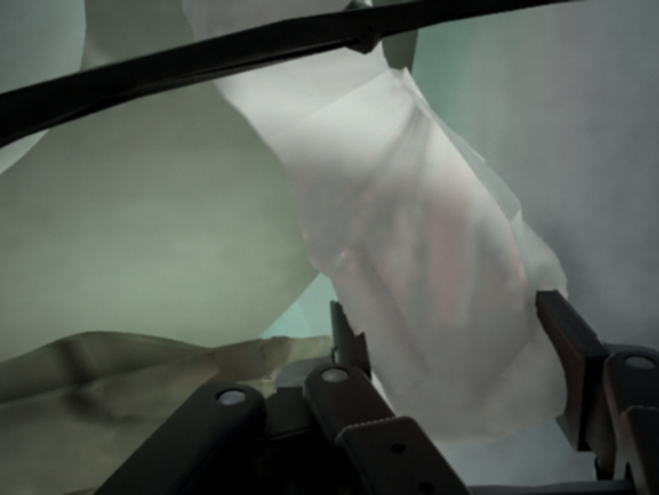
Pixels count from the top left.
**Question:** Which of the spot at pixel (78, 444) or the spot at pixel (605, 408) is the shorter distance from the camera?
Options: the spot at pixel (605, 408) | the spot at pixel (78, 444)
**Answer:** the spot at pixel (605, 408)

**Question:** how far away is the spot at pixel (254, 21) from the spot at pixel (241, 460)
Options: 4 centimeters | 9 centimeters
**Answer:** 9 centimeters

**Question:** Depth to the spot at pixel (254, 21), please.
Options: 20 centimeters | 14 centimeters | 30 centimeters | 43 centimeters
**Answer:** 14 centimeters

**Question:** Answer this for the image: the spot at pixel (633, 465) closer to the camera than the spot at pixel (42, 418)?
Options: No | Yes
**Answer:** Yes

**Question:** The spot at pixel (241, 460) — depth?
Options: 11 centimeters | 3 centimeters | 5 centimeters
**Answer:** 11 centimeters

